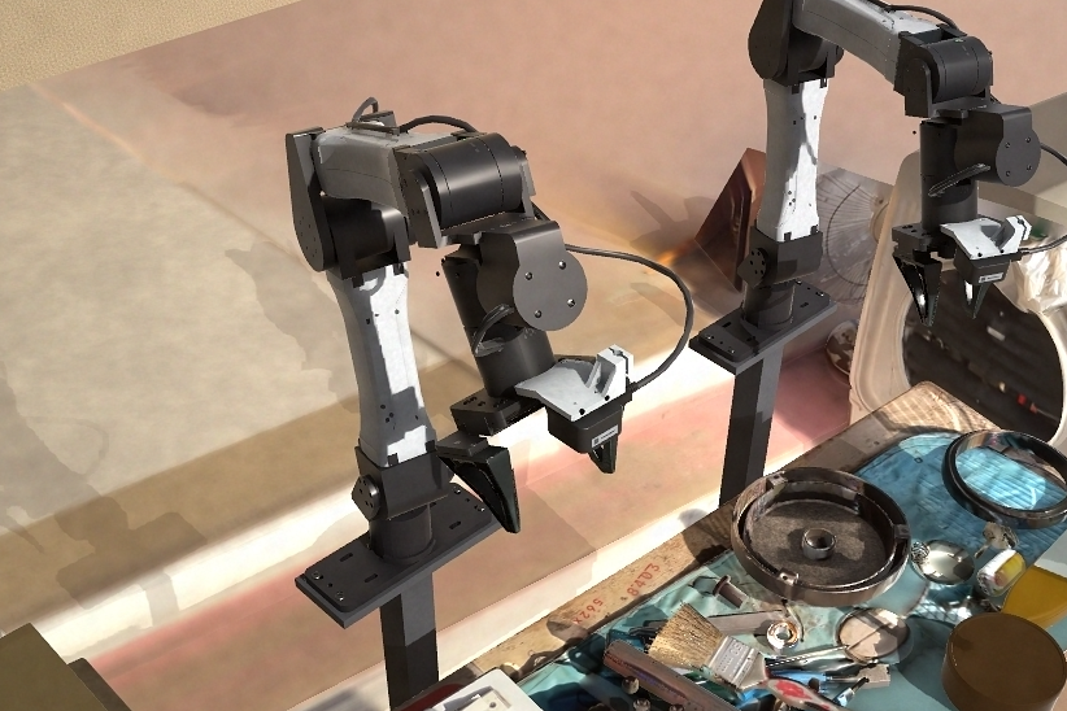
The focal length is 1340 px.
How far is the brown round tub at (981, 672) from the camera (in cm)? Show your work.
True size ≈ 11.3 cm
Opposite edges: (946, 643), (1057, 699)
Size in pixels = √((1057 − 946)² + (699 − 643)²) = 124 px
Distance = focal length × true size / size in pixels = 1340 × 11.3 / 124 = 122.1 cm
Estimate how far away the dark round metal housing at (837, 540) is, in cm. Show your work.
True size ≈ 18.8 cm
Opposite edges: (732, 520), (908, 555)
Size in pixels = √((908 − 732)² + (555 − 520)²) = 179 px
Distance = focal length × true size / size in pixels = 1340 × 18.8 / 179 = 140.7 cm
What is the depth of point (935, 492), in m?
1.541
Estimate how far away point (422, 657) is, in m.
1.491
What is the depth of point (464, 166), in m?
0.936
